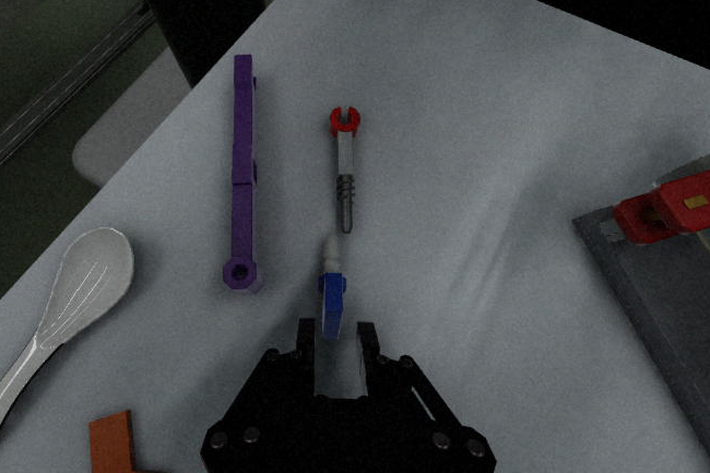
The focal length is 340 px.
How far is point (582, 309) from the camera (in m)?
0.203
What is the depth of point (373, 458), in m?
0.102
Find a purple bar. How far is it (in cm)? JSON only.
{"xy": [237, 272], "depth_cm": 19.0}
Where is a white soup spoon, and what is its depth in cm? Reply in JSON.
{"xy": [90, 290], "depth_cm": 20.5}
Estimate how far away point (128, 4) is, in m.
1.101
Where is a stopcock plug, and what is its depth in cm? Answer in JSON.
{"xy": [331, 255], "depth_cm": 20.0}
